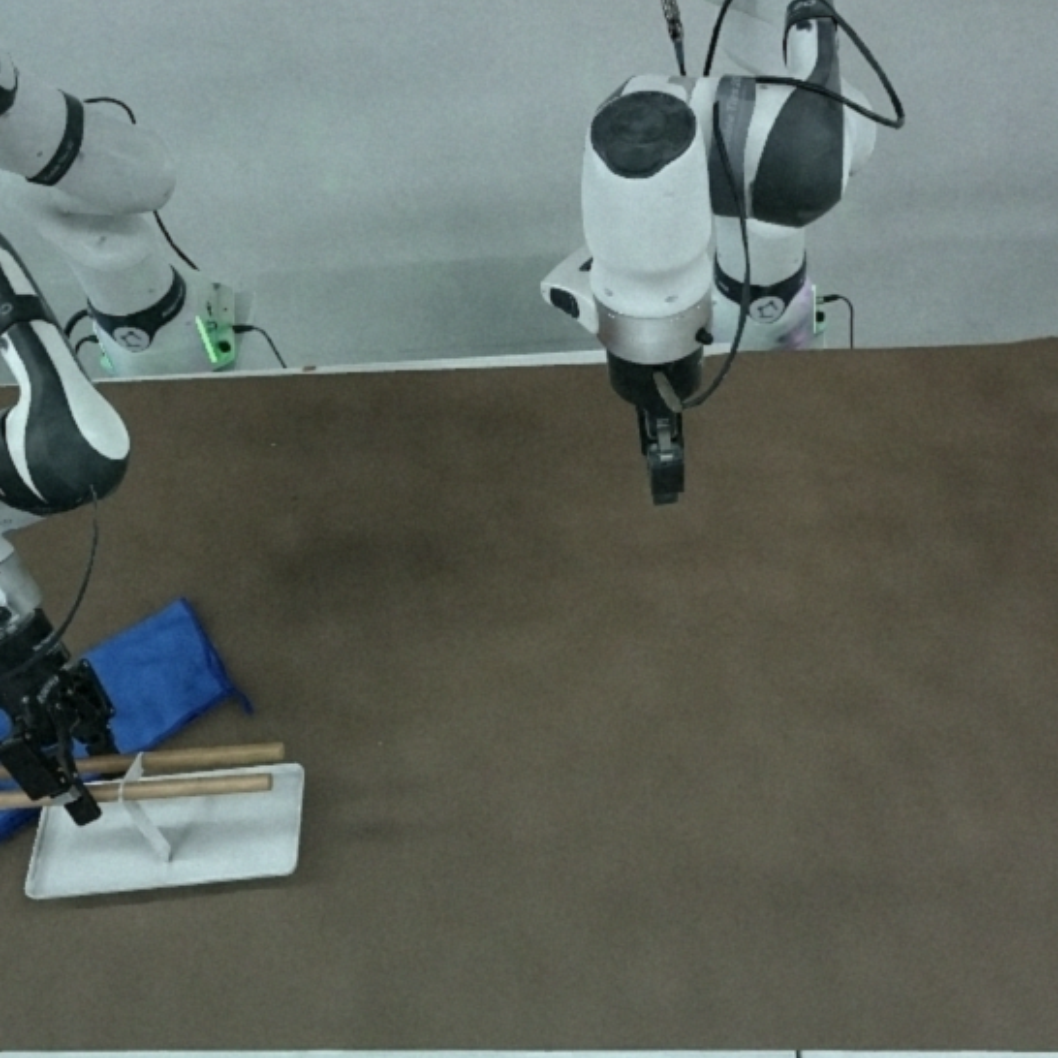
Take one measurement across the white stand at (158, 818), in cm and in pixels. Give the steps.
Actual span ≈ 24.4 cm
Opposite edges: (37, 830), (301, 804)
Apparent span = √((301 - 37)² + (830 - 804)²) = 265 px
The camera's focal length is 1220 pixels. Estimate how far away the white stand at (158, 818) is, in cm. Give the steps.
Depth = focal length × actual span / apparent span = 1220 × 24.4 / 265 = 112.3 cm
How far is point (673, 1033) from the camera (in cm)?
102.0
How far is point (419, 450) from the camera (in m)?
1.461
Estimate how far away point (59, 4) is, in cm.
178.9
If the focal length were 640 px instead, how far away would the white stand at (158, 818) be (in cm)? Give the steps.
Depth = focal length × actual span / apparent span = 640 × 24.4 / 265 = 58.9 cm
